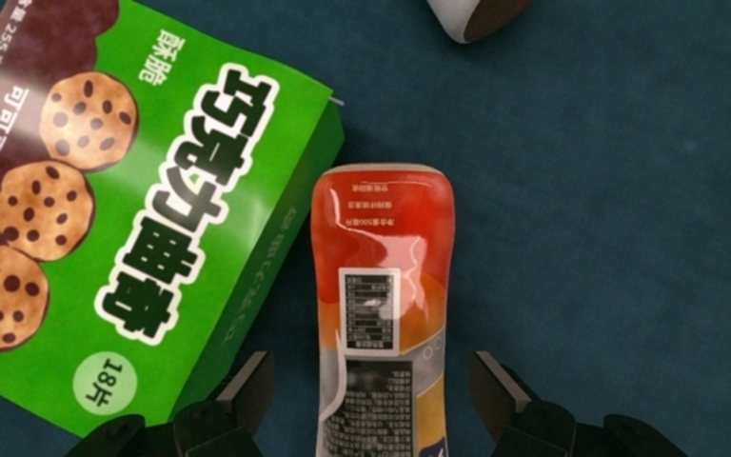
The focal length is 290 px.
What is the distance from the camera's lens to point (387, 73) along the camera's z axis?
0.566 feet

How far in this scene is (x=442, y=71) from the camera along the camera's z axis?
0.565 ft

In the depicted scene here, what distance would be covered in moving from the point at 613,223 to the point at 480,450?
0.148 meters

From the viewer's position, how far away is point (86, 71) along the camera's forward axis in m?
0.117

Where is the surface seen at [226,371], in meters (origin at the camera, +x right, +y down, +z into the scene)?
(-0.076, 0.079, 0.161)

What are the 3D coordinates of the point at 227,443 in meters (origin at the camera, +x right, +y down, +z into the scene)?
(-0.031, 0.048, 0.066)

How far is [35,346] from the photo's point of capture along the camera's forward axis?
11.3cm

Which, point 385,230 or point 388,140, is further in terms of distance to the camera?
point 388,140

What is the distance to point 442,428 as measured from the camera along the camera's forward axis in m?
0.115

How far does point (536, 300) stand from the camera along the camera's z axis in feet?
0.545

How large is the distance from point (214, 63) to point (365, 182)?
7.7cm

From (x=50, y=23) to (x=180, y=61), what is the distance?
0.178ft

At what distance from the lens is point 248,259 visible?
0.114 meters

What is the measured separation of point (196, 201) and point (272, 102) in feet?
0.160

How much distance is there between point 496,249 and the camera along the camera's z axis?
168mm

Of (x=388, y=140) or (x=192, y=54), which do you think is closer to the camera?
(x=192, y=54)
